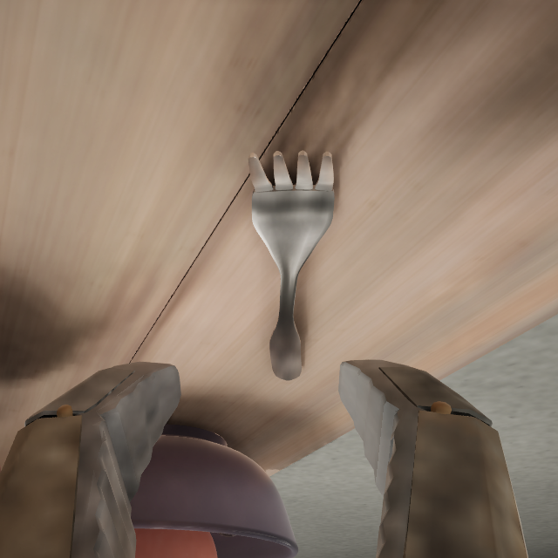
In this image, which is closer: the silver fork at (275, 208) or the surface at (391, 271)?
The silver fork at (275, 208)
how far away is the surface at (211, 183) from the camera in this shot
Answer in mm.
186 millimeters
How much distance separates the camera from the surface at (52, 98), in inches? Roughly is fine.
6 inches
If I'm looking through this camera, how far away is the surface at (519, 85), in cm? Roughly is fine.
15 centimeters
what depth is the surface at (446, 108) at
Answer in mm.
161 millimeters
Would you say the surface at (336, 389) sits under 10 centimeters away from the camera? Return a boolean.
False
